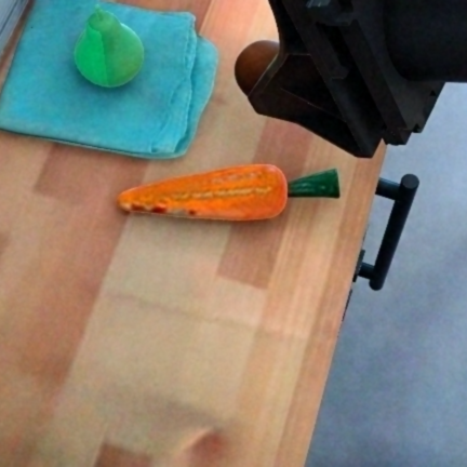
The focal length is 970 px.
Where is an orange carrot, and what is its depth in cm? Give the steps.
Pixel: (262, 198)
Endpoints: (115, 201), (339, 186)
Size in the image = √((339 - 115)² + (201 - 186)²) = 225 px
Real size ≈ 12.8 cm
Distance = focal length · real size / size in the image = 970 · 12.8 / 225 = 55.2 cm
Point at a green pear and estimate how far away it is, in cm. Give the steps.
Pixel: (101, 57)
Endpoints: (80, 36), (141, 66)
Size in the image = √((141 - 80)² + (66 - 36)²) = 68 px
Real size ≈ 4.0 cm
Distance = focal length · real size / size in the image = 970 · 4.0 / 68 = 57.1 cm
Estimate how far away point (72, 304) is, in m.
0.539
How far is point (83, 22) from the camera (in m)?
0.611
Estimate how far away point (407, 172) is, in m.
1.195
